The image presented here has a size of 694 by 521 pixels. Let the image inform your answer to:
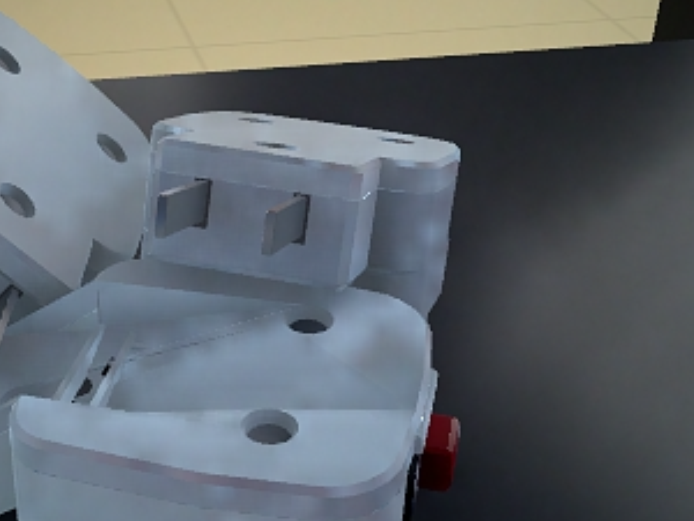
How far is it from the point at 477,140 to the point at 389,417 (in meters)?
0.18

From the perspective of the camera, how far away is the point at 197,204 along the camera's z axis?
161mm

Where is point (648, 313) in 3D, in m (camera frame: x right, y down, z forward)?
(0.058, 0.010, 0.261)

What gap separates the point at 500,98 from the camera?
0.35 metres

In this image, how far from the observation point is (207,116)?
20.3 cm

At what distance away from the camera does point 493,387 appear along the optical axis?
0.24m

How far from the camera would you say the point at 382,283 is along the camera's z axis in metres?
0.18

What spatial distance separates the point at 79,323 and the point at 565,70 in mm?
223

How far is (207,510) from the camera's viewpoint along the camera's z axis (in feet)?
0.45

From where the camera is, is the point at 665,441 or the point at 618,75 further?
the point at 618,75

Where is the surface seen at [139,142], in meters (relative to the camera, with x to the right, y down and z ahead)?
(-0.035, -0.020, 0.224)

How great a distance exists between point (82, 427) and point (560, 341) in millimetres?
129

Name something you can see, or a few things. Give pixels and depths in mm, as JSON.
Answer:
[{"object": "white electrical fitting", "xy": [334, 216], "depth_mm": 163}]

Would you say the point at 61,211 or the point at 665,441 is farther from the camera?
the point at 665,441

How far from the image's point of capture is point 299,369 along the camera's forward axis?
156 millimetres

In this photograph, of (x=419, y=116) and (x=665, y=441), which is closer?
(x=665, y=441)

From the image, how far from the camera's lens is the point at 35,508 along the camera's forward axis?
5.67 inches
